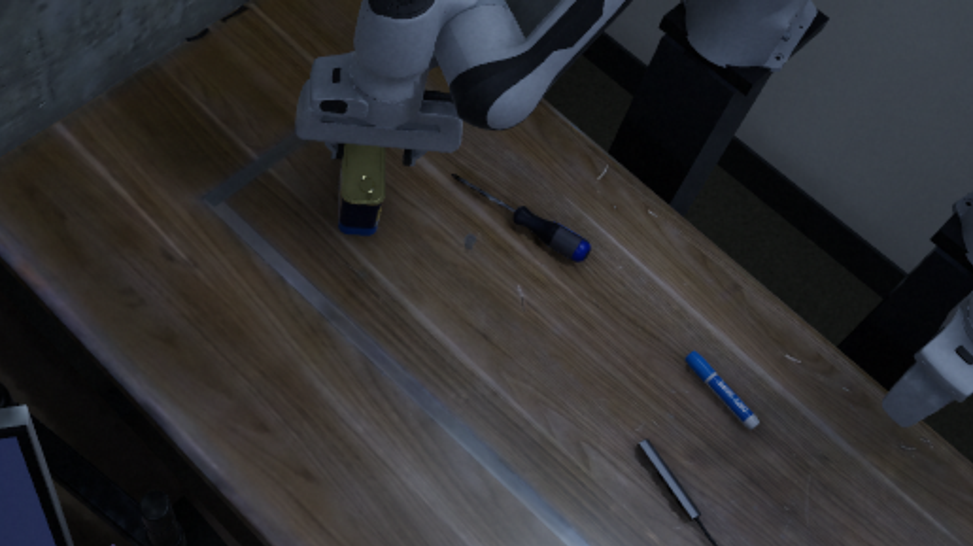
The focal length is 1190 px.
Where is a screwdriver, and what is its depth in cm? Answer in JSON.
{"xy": [573, 242], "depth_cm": 155.8}
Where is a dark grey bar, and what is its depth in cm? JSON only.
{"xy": [671, 486], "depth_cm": 143.1}
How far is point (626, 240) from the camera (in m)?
1.610
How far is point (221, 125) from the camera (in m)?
1.624
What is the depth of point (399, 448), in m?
1.432
